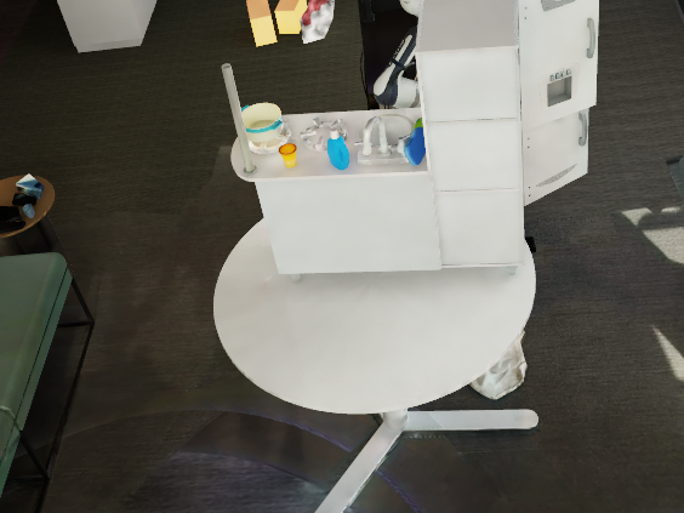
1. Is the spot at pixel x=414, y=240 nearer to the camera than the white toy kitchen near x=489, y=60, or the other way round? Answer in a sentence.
Looking at the white toy kitchen near x=489, y=60 and the spot at pixel x=414, y=240, the camera sits closer to the white toy kitchen near x=489, y=60.
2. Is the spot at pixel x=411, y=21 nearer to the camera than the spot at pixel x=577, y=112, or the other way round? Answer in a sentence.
Looking at the spot at pixel x=577, y=112 and the spot at pixel x=411, y=21, the camera sits closer to the spot at pixel x=577, y=112.
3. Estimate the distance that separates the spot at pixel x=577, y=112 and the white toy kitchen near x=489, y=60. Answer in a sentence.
The 3D distance between the spot at pixel x=577, y=112 and the white toy kitchen near x=489, y=60 comes to 65 centimeters.
